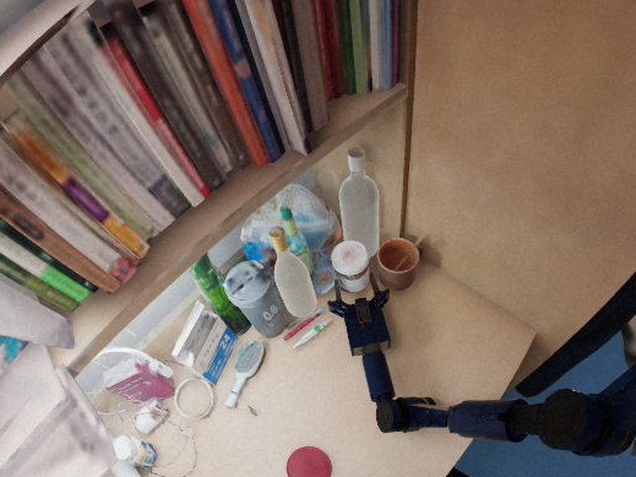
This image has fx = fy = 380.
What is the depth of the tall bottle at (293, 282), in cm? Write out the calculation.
Real span ~ 6.8 cm
Opposite edges: (278, 288), (309, 277)
Span in the image = sqrt((309 - 278)**2 + (288 - 277)**2) = 33 px
Depth = focal length * real span / span in the image = 380 * 6.8 / 33 = 78.3 cm
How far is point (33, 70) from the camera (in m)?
0.204
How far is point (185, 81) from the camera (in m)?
0.345
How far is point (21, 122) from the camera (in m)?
0.209
